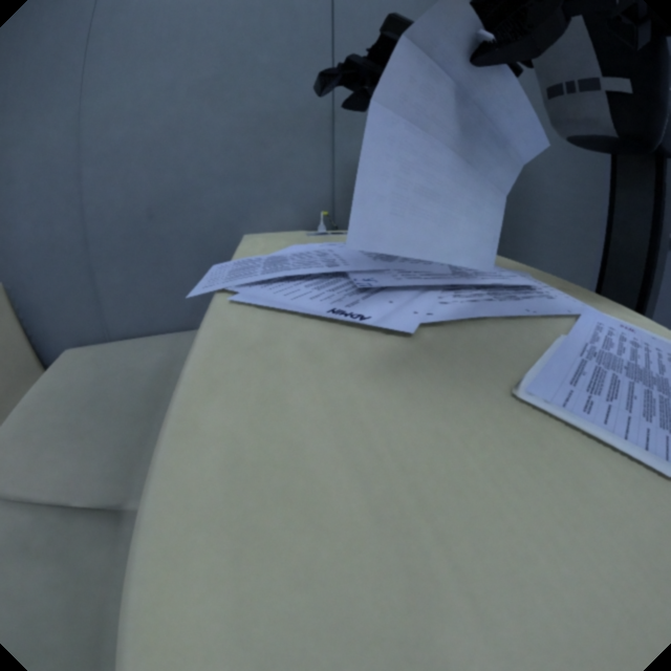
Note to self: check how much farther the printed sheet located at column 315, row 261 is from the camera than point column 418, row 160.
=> Roughly 25 cm.
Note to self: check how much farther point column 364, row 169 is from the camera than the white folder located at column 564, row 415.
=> Roughly 3 cm.
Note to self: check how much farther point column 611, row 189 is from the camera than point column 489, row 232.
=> Roughly 13 cm.
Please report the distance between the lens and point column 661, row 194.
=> It's about 33 cm away.
